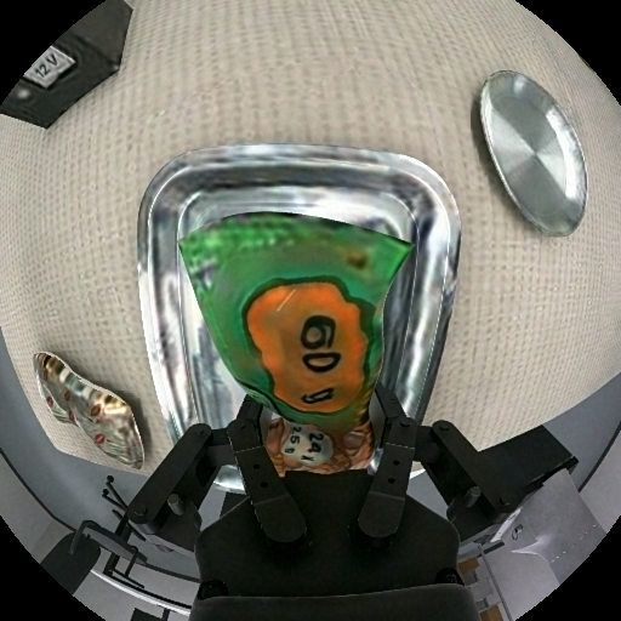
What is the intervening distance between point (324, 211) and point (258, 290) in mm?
70

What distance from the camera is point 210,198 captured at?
0.14m

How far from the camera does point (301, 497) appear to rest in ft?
0.23

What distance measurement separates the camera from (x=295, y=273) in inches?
3.94

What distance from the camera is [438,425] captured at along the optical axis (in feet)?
0.33

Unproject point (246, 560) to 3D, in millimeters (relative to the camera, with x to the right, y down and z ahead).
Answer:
(-18, 70, 45)

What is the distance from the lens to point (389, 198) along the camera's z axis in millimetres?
140

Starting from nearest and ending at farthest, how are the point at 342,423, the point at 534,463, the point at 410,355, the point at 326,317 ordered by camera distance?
the point at 326,317
the point at 342,423
the point at 410,355
the point at 534,463

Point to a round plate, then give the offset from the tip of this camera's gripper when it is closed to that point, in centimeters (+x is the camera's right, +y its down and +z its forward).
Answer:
[535,167], offset (17.7, -16.9, -2.2)

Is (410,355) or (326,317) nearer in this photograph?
(326,317)

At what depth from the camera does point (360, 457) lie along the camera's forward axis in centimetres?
13.0

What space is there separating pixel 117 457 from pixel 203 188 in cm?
25.1

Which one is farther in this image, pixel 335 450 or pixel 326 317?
pixel 335 450

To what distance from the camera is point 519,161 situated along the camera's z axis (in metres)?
0.13

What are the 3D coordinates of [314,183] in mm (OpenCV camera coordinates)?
(2, -73, 136)

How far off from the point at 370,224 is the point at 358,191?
22mm

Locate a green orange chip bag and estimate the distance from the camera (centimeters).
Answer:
[262, 297], 9.9 centimeters

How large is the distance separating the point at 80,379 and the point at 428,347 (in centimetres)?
29.0

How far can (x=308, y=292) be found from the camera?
0.325ft
